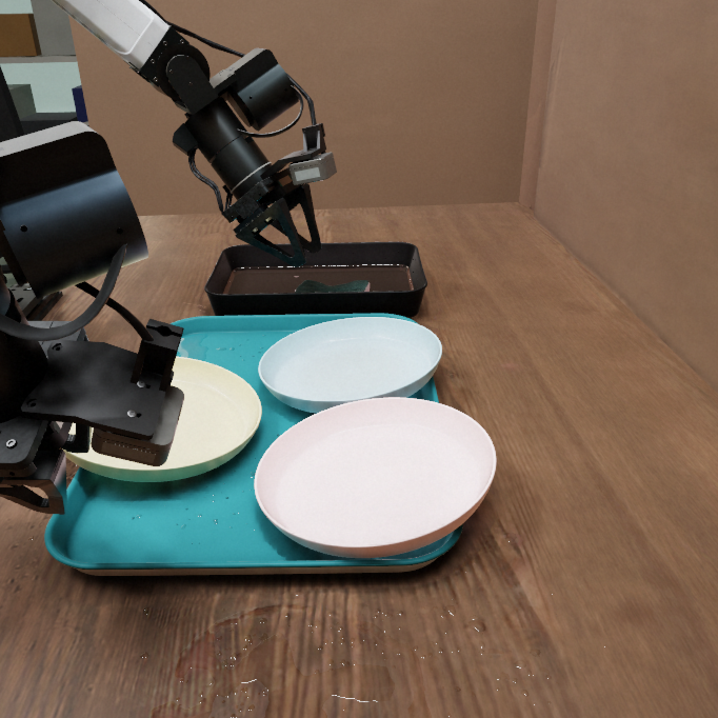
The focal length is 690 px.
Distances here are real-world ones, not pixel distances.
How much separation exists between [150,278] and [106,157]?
0.679 meters

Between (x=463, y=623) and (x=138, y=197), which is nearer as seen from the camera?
(x=463, y=623)

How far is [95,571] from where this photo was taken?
461 mm

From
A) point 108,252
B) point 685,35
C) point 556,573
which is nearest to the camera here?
point 108,252

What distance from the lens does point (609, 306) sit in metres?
0.868

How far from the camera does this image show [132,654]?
0.413 meters

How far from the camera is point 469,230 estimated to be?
116.0 centimetres

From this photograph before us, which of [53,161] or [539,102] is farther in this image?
[539,102]

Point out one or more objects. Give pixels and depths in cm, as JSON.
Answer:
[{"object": "pale pink plate", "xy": [340, 464], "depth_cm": 55.6}, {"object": "light blue plate", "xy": [365, 352], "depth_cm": 72.8}]

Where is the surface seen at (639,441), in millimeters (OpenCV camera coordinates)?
(246, 72, 606)

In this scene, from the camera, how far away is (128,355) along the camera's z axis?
1.267 feet

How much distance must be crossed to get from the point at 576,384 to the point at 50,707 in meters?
0.530

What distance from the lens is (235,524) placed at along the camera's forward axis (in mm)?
510

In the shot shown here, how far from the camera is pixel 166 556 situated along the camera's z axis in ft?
1.581

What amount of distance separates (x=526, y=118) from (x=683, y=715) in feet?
3.530

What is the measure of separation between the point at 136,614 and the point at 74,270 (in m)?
0.235

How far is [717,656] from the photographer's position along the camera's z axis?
40.9 cm

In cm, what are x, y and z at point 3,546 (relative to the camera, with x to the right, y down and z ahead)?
(-25.9, 13.7, 49.6)
